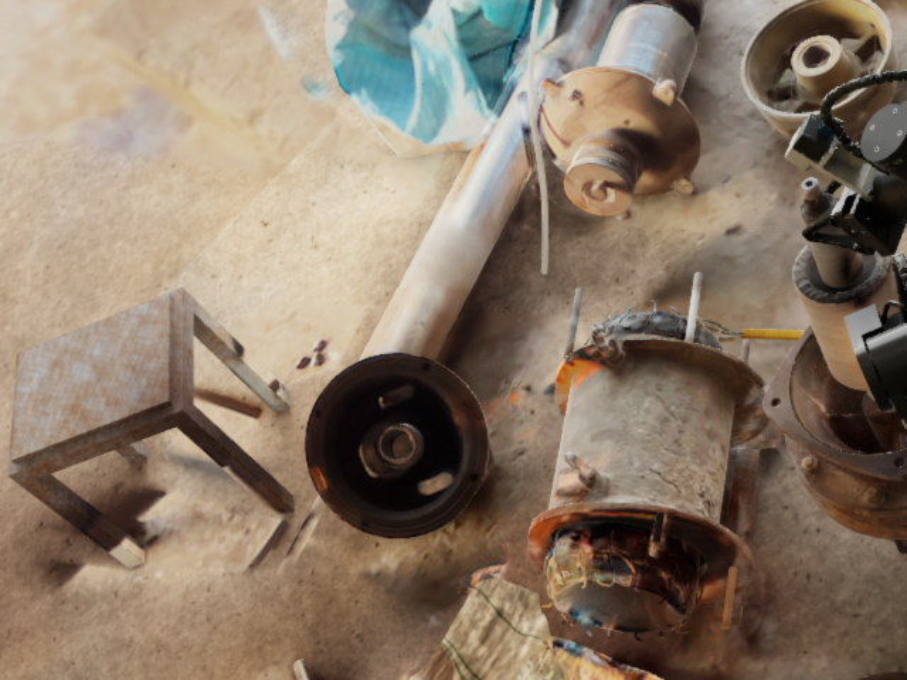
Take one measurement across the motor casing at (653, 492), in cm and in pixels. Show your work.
Actual span ≈ 41.5 cm
Opposite edges: (635, 638), (677, 310)
Span in the image = √((677 - 635)² + (638 - 310)²) = 331 px
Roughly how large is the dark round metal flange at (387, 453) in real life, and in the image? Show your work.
Actual span ≈ 26.1 cm
Opposite edges: (331, 510), (461, 380)
Span in the image = √((461 - 331)² + (510 - 380)²) = 184 px
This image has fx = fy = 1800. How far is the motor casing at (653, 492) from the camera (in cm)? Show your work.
Depth = focal length × actual span / span in the image = 1800 × 41.5 / 331 = 225.7 cm
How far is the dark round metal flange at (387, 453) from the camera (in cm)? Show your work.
Depth = focal length × actual span / span in the image = 1800 × 26.1 / 184 = 255.3 cm
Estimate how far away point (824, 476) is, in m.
2.035
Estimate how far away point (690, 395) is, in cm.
219.6
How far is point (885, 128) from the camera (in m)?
1.621
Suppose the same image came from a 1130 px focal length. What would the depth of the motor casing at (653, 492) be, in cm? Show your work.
Depth = focal length × actual span / span in the image = 1130 × 41.5 / 331 = 141.7 cm
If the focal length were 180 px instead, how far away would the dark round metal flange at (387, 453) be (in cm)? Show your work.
Depth = focal length × actual span / span in the image = 180 × 26.1 / 184 = 25.5 cm
